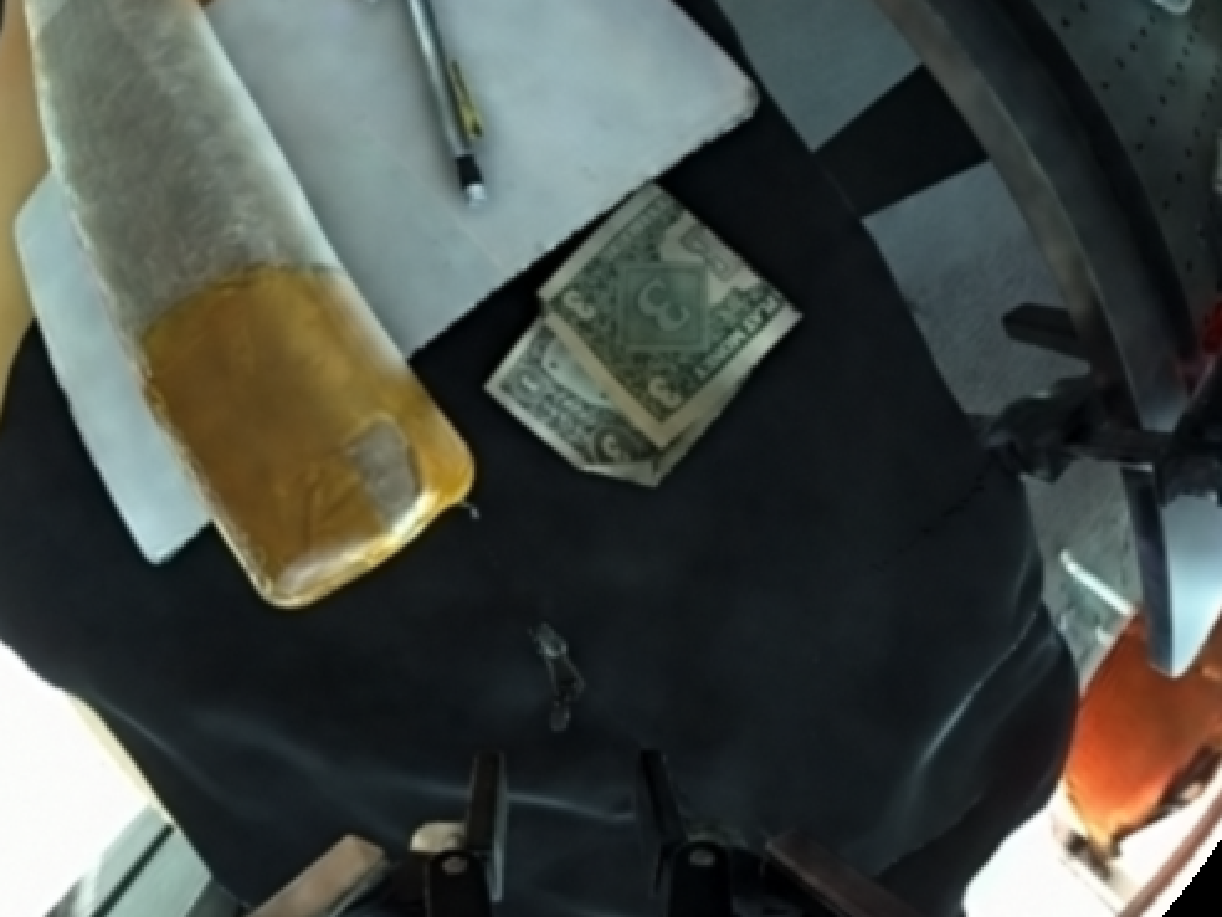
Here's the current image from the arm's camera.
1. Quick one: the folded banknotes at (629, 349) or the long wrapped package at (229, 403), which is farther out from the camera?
the folded banknotes
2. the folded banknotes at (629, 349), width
89mm
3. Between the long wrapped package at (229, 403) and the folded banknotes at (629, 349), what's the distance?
118mm
